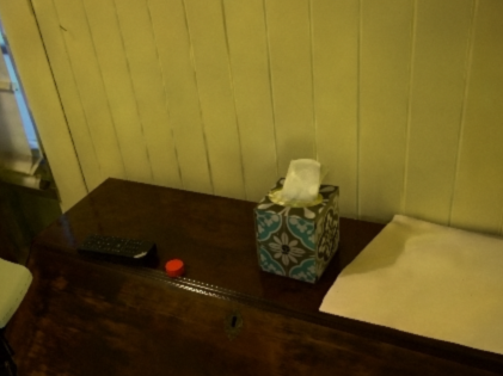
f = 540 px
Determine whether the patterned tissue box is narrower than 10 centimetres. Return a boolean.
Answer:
False
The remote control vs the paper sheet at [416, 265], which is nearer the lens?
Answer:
paper sheet
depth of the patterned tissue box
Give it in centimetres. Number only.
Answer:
89.3
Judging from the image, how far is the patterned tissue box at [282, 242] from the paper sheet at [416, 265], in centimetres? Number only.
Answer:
23.2
